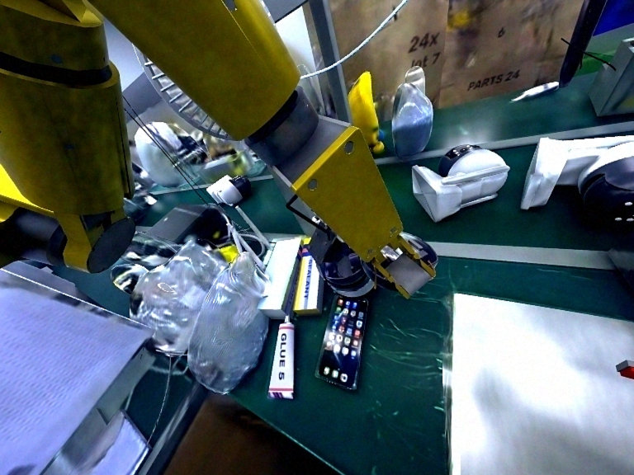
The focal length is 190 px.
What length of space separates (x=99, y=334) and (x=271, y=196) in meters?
0.723

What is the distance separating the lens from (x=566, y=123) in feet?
1.948

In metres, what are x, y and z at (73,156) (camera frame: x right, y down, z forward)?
(-0.157, -0.052, 0.125)

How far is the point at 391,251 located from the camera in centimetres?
26.8

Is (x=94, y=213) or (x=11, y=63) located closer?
(x=11, y=63)

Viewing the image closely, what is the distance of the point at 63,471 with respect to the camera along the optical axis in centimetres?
41.0

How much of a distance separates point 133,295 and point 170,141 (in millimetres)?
1466

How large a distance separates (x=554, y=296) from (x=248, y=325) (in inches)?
22.55

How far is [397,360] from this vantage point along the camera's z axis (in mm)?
346

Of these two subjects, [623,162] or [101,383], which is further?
[101,383]

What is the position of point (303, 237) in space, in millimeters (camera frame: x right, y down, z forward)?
(-46, -1, 656)

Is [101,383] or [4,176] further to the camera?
[101,383]

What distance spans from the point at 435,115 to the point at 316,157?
114.5 cm

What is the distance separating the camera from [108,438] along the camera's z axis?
0.421m

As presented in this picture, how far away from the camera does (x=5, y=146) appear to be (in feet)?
0.369

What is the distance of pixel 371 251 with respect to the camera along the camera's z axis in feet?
0.480

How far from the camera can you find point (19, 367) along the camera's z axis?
1.021 feet
